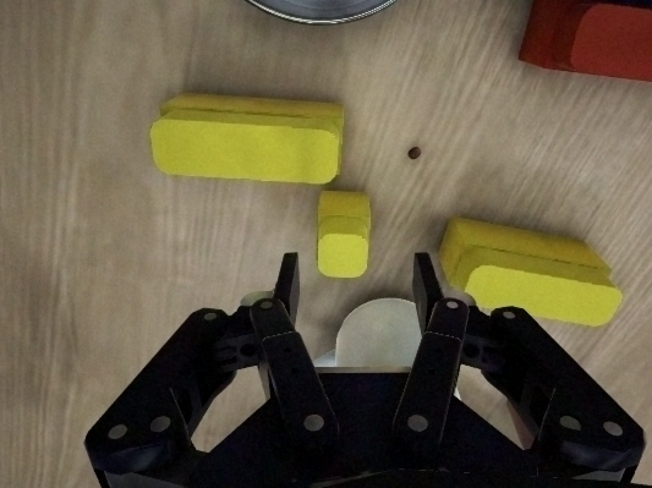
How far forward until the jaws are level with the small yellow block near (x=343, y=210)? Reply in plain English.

The gripper's remaining advance to be level with the small yellow block near (x=343, y=210) is 6.7 cm.

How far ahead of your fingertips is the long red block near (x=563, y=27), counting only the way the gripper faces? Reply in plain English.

To be level with the long red block near (x=563, y=27), the gripper must still advance 5.4 cm.

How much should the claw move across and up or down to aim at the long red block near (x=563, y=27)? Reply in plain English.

Aligning the claw with the long red block near (x=563, y=27) in the gripper's own frame takes 9.6 cm right and 9.7 cm up.

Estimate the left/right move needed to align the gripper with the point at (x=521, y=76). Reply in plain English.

The left-right offset of the point at (x=521, y=76) with respect to the end effector is 9.7 cm right.

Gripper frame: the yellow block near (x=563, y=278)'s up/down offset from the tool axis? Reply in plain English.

According to the wrist camera, the yellow block near (x=563, y=278) sits relative to the claw's center line at 3.0 cm down.

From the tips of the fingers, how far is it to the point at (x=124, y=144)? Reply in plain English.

Straight-line range from the fingertips to the point at (x=124, y=144): 17.6 cm.

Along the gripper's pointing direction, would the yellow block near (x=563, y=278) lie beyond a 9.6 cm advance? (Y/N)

N

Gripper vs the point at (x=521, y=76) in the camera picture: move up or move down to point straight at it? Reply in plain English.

In image space, the end effector points at the point at (x=521, y=76) after moving up.

